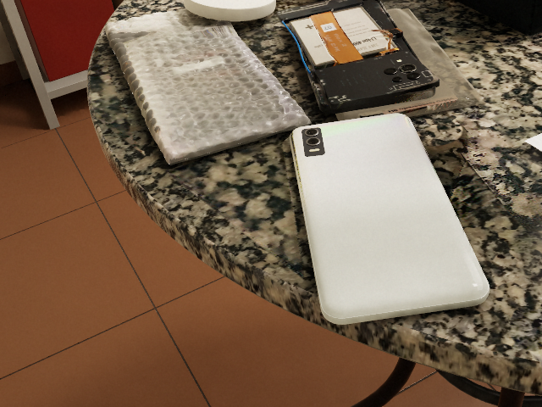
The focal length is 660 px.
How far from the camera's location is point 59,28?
1.897 meters

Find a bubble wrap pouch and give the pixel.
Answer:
(177,77)

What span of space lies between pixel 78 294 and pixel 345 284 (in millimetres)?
1204

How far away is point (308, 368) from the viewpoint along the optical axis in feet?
3.893

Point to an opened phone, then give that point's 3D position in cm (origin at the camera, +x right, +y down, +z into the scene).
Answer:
(366, 58), at (6.6, -10.0, 45.4)

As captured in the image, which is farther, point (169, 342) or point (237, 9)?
point (169, 342)

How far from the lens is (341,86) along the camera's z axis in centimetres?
42.2

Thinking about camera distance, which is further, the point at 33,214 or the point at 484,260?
the point at 33,214

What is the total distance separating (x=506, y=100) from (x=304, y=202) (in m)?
0.160

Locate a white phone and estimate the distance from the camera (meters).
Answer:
(362, 172), 0.358 meters

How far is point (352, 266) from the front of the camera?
11.93 inches

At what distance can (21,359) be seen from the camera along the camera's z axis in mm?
1279

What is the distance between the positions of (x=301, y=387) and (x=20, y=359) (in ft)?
1.822

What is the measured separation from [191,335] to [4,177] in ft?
2.735

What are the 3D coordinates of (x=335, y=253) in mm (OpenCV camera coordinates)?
(31, 23, 311)

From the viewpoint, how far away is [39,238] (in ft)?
5.140

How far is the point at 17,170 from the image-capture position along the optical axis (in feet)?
5.951

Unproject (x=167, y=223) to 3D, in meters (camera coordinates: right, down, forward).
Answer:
(-0.058, 0.011, 0.368)

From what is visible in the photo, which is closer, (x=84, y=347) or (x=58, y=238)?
(x=84, y=347)

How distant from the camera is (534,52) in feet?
1.506
